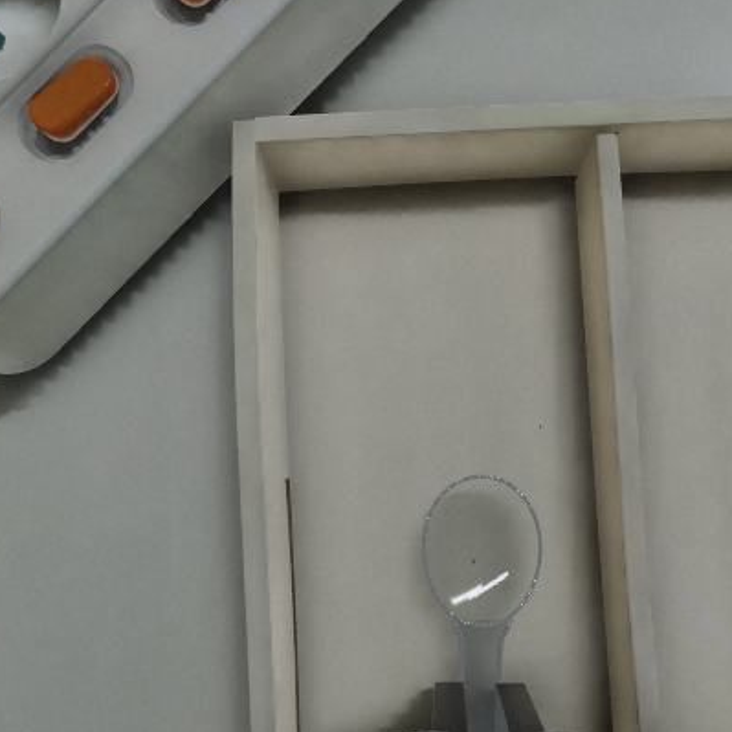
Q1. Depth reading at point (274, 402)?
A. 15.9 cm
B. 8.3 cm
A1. A. 15.9 cm

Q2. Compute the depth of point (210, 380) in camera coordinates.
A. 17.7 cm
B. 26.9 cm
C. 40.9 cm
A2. A. 17.7 cm

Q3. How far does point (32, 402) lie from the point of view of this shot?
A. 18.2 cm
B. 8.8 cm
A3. A. 18.2 cm

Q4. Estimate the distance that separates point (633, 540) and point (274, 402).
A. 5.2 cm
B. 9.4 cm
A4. B. 9.4 cm

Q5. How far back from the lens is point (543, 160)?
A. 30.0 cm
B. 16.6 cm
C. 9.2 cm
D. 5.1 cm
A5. B. 16.6 cm

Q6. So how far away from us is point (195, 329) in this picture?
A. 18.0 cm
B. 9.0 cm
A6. A. 18.0 cm

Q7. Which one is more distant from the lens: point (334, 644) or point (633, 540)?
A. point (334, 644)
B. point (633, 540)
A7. A. point (334, 644)

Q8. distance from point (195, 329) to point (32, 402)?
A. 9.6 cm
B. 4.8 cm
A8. B. 4.8 cm

